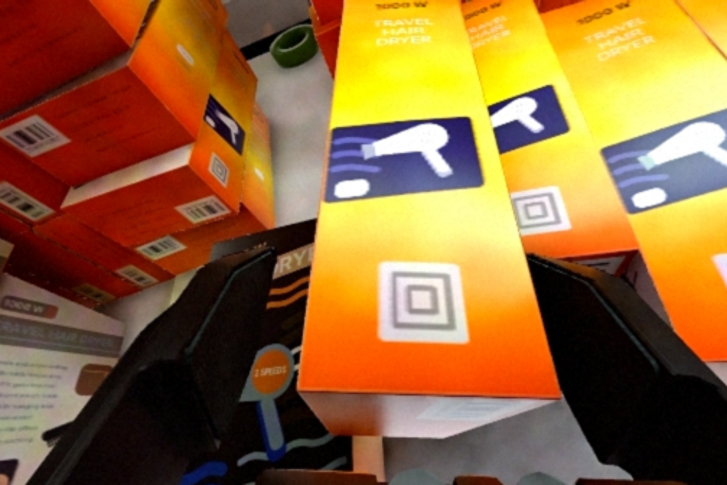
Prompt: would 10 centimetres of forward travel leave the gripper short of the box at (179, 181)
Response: yes

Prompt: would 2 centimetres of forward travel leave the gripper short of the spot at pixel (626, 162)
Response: yes

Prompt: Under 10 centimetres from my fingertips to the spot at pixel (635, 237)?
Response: yes

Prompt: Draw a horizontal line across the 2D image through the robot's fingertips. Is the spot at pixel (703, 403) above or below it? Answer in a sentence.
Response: In the 2D image, the spot at pixel (703, 403) is below the robot's fingertips.

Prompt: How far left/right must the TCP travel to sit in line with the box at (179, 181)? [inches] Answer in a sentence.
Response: For the fingers to line up with the box at (179, 181), the hand should shift 6 inches to the left.

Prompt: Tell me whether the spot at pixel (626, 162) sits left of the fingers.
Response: no

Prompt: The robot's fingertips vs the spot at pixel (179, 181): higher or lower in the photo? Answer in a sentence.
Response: The robot's fingertips are lower in the photo.

